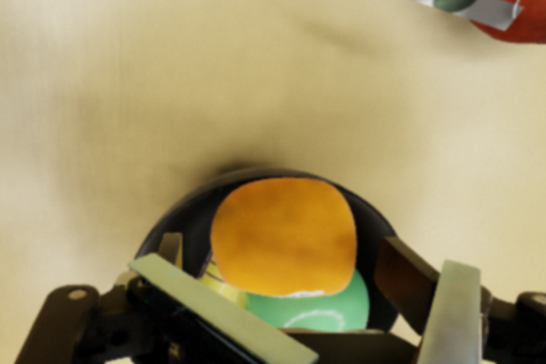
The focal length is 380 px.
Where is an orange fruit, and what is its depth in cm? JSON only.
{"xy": [305, 248], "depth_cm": 15.7}
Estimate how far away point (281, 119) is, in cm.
24.7
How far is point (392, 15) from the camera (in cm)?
22.2
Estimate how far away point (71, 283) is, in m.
0.298
